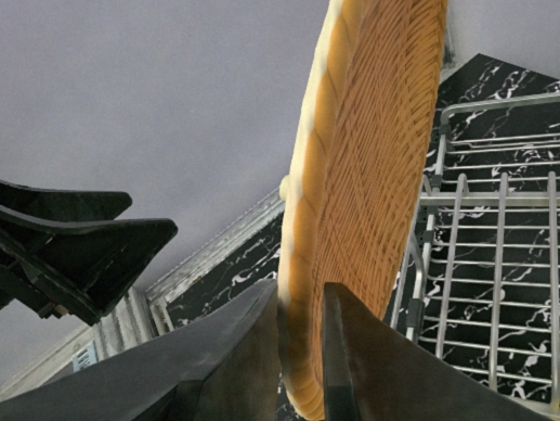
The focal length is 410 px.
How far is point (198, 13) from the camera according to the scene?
570 millimetres

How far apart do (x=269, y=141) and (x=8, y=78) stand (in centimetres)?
36.2

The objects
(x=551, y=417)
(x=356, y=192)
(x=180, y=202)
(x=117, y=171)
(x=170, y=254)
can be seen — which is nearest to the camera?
(x=356, y=192)

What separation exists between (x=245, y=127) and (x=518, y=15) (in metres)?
0.465

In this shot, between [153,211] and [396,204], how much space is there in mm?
550

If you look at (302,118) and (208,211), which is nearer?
(302,118)

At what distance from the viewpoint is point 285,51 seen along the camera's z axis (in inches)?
25.59

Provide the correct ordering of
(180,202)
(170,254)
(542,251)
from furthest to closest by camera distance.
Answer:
(170,254)
(180,202)
(542,251)

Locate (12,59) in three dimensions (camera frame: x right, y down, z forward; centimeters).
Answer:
(-30.5, -17.4, 51.6)

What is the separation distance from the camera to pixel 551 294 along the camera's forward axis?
20.6cm

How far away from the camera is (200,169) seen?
69.6cm

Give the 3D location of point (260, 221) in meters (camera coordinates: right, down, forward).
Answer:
(-0.032, 0.020, 0.736)

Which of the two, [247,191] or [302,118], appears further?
[247,191]

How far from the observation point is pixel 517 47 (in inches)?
25.07

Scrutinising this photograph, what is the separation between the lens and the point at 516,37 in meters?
0.626

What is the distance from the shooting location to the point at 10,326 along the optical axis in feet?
2.287

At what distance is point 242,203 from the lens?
770 millimetres

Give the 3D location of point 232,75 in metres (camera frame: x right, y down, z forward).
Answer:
(-0.069, -0.204, 0.634)

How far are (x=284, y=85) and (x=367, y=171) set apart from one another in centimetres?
54.6

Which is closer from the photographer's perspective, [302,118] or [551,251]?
[302,118]

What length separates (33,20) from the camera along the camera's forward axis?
19.84 inches

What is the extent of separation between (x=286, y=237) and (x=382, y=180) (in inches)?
5.25

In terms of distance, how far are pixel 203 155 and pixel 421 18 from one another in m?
0.547
